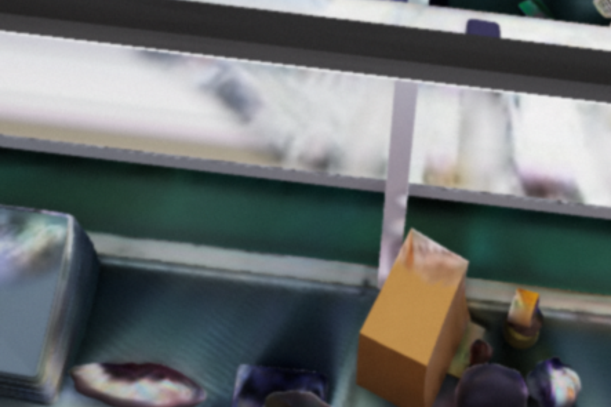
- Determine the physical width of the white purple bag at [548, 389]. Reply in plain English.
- I'd estimate 0.09 meters.
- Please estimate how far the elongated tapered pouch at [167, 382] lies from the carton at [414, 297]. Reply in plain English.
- Around 0.54 meters, point to point.
